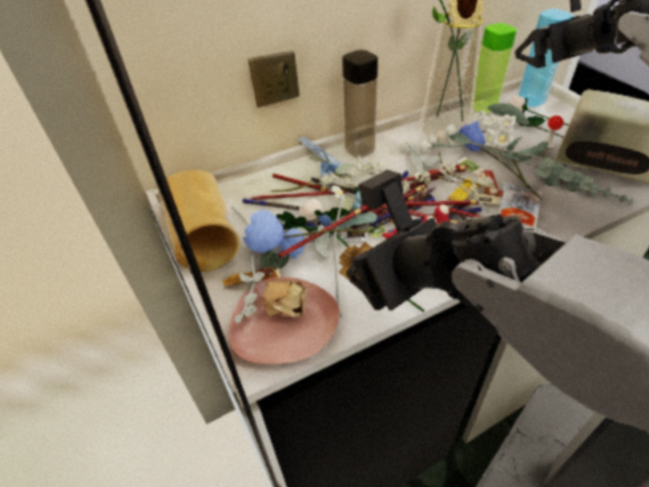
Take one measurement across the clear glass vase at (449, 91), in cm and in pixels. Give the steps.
Physical size ~ 20.1 cm
Edge pixels: (445, 130), (458, 25)
Size in the image = sqrt((458 - 445)**2 + (130 - 25)**2) = 106 px
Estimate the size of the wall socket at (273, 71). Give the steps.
Physical size ~ 8.7 cm
Edge pixels: (270, 54), (280, 102)
Size in the image = sqrt((280 - 270)**2 + (102 - 54)**2) = 49 px
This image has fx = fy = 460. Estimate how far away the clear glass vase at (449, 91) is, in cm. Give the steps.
Depth = focal length * physical size / size in the image = 460 * 20.1 / 106 = 87.2 cm
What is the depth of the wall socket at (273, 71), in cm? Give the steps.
Depth = focal length * physical size / size in the image = 460 * 8.7 / 49 = 81.7 cm
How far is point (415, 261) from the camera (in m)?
0.466
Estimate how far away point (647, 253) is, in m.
2.019
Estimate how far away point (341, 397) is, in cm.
74.5
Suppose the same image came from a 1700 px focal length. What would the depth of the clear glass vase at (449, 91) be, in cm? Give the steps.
Depth = focal length * physical size / size in the image = 1700 * 20.1 / 106 = 322.4 cm
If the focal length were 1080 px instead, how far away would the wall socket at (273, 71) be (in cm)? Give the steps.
Depth = focal length * physical size / size in the image = 1080 * 8.7 / 49 = 191.8 cm
